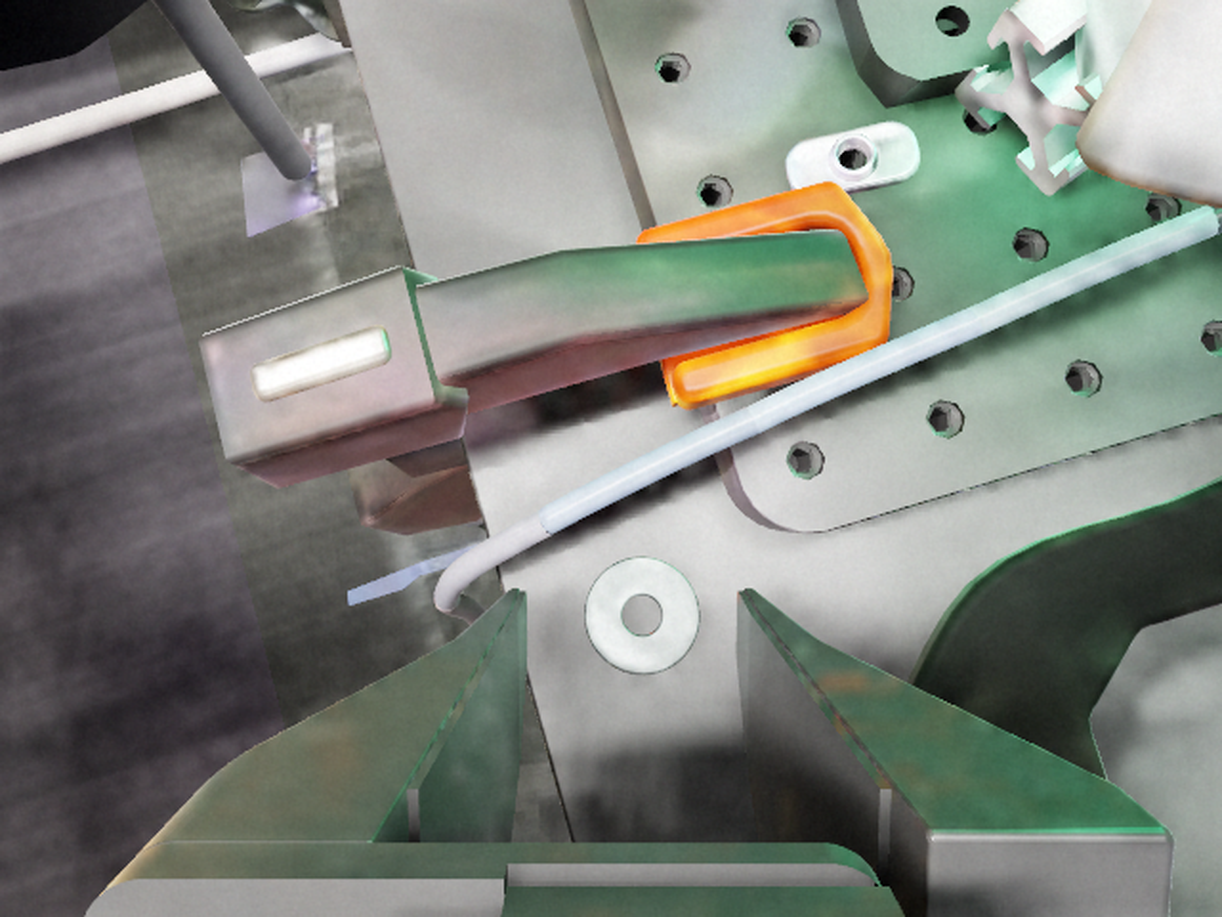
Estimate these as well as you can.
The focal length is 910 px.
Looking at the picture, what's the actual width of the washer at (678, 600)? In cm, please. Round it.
2 centimeters.
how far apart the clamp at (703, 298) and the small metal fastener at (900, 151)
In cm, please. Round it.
6 centimeters.
